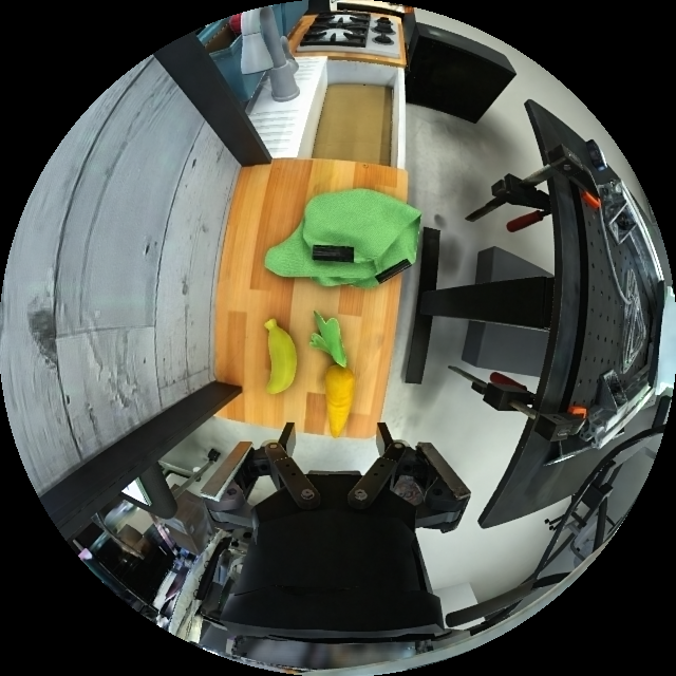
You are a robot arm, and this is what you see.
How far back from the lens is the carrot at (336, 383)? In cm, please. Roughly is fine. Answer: 27 centimeters.
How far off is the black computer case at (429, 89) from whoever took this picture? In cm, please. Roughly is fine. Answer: 58 centimeters.
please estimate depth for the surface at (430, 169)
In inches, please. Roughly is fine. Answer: 30 inches.
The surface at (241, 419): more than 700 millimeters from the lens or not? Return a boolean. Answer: False
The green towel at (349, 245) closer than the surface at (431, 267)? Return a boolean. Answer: True
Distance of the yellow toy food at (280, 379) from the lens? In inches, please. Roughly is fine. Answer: 11 inches.
